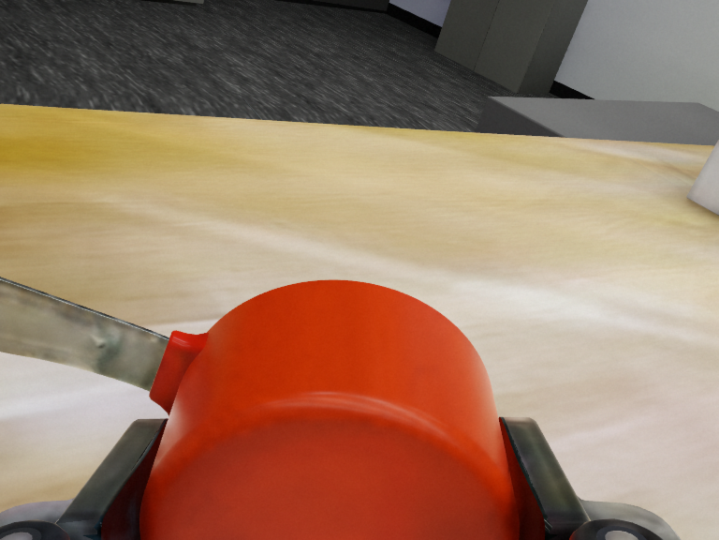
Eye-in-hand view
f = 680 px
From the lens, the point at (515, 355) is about 9.8 inches away.
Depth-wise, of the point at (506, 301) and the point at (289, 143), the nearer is the point at (506, 301).
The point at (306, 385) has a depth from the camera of 3.7 inches.
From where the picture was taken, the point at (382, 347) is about 4.1 inches away.
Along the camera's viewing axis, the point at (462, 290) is 11.1 inches out.
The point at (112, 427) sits 6.8 inches from the camera.
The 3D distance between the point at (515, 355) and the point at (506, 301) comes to 1.5 inches.
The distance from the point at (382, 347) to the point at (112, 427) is 3.9 inches.
